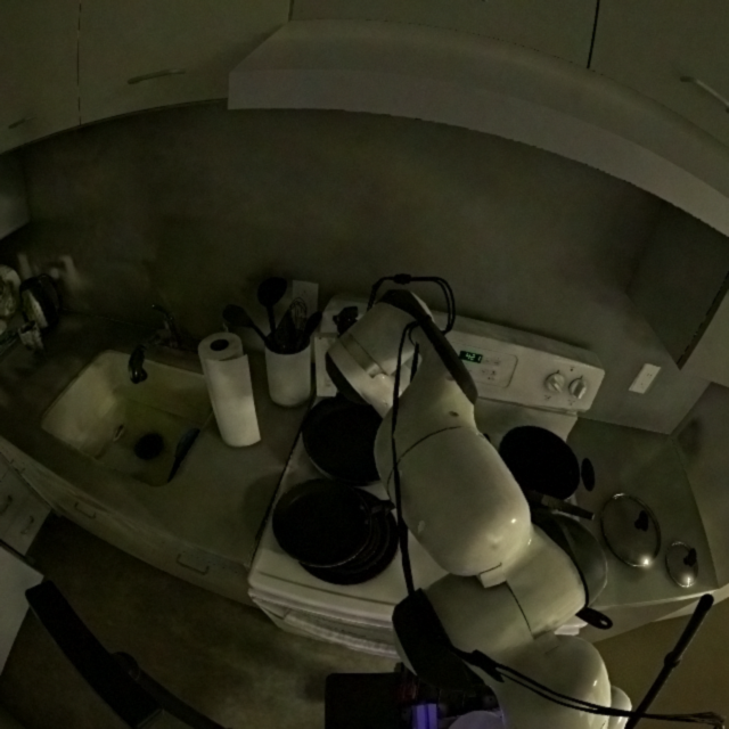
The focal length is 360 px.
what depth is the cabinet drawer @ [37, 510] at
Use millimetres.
1138
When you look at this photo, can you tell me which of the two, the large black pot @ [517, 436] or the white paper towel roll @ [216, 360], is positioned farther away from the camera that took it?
large black pot
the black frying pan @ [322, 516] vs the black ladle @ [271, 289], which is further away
black ladle
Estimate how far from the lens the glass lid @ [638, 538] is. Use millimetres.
671
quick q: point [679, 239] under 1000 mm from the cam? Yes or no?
Yes
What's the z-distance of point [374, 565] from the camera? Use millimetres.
673
